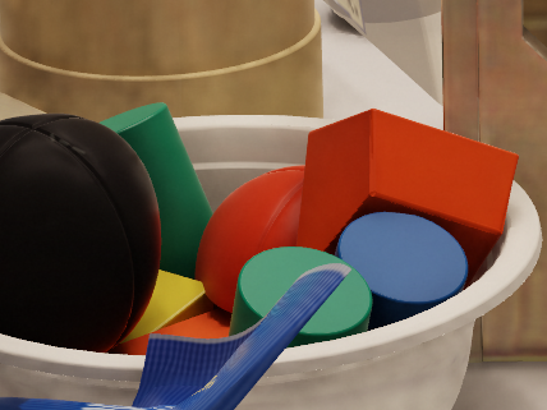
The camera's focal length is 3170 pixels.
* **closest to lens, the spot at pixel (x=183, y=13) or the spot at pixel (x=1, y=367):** the spot at pixel (x=1, y=367)
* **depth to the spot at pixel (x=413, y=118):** 980 millimetres
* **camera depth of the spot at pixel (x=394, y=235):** 716 millimetres
